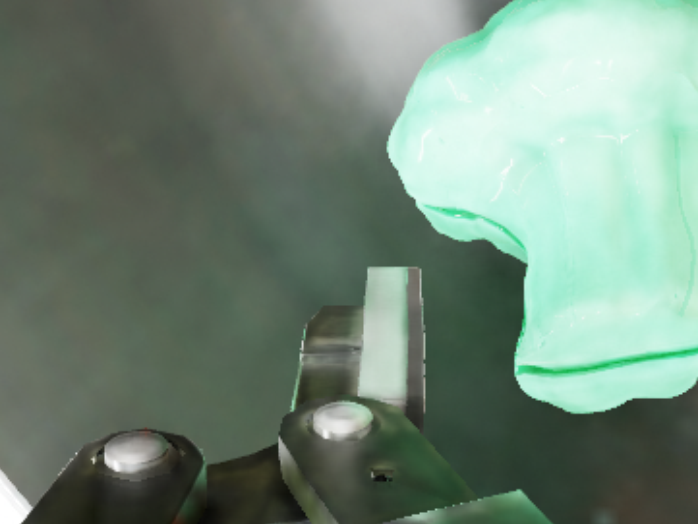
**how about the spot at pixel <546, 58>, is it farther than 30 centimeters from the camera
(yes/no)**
No

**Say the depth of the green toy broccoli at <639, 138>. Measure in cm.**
17.4

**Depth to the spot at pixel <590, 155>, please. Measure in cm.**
17.4

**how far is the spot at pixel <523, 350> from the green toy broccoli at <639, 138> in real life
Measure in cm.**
3.2

